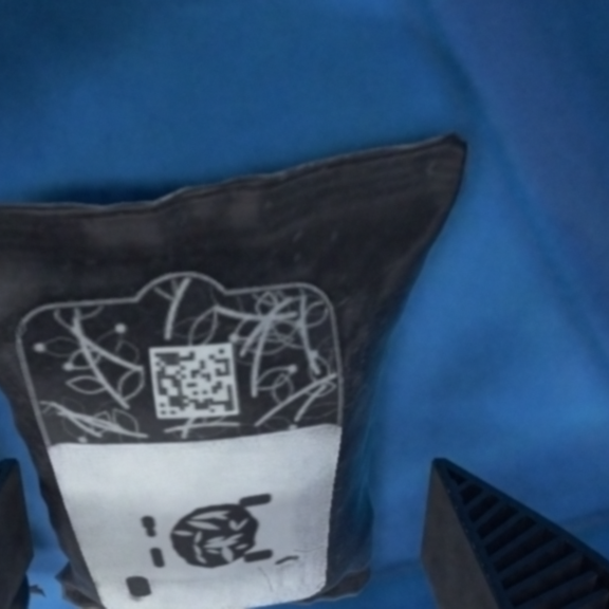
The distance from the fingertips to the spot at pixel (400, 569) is 0.077 m.
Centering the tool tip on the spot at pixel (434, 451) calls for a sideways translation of 0.051 m right.
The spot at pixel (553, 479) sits 0.083 m from the gripper's fingertips.
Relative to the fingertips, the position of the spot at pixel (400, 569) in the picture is lower.
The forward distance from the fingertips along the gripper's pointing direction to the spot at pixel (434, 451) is 0.007 m.
